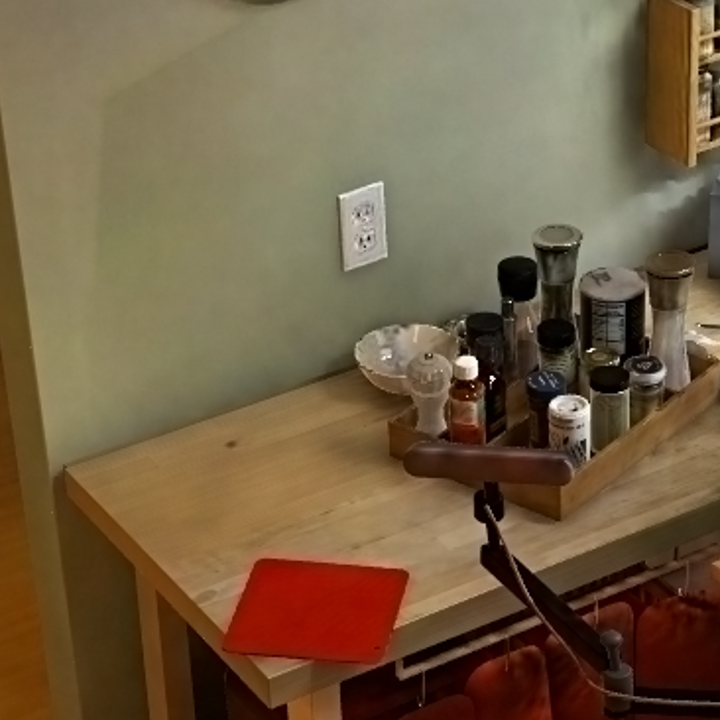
Seen from the camera, the red mat at (349, 608) lies at a depth of 2.84 m.
The red mat at (349, 608) lies at a distance from the wooden spice shelf at (677, 71) of about 0.94 m.
Pixel (329, 520) sits 3.01 m from the camera.
The actual distance between pixel (174, 290) and pixel (604, 4) is close to 0.70 m.
From the look of it, the wooden spice shelf at (677, 71) is 3.32 m from the camera.
From the lens, pixel (174, 290) is about 3.13 m away.
Going straight from pixel (362, 34) to pixel (502, 599) covers 0.75 m.
Pixel (502, 599) appears at a camera distance of 2.88 m.
